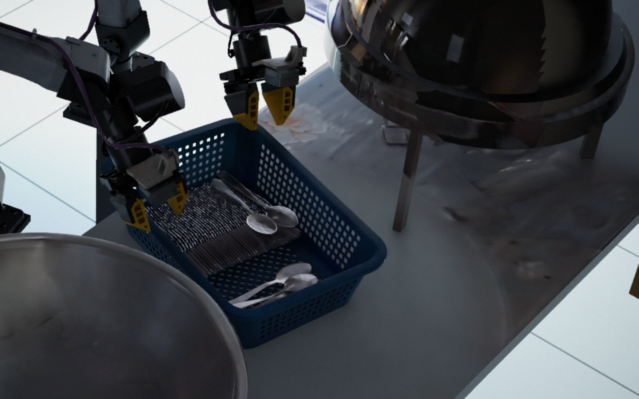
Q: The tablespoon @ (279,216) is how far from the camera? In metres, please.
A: 2.26 metres
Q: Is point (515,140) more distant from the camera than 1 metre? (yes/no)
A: Yes
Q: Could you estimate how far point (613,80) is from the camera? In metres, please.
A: 2.25 metres
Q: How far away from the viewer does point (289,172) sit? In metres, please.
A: 2.29 metres
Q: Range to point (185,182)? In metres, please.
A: 2.08 metres
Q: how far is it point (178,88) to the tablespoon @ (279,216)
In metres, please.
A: 0.32 metres
